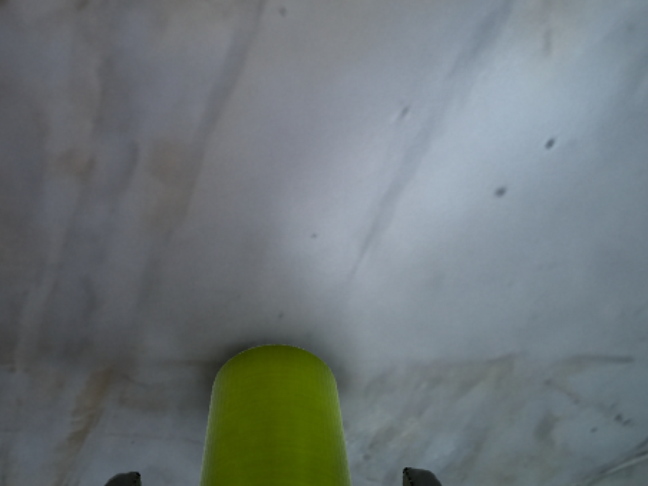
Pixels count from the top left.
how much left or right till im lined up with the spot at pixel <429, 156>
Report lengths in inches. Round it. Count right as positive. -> 1
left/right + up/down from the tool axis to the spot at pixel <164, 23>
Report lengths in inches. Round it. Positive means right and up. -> (-1, 3)
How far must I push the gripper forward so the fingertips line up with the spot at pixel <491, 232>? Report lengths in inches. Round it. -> 1
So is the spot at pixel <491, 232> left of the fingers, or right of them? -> right
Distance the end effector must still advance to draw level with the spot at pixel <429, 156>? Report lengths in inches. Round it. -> 1
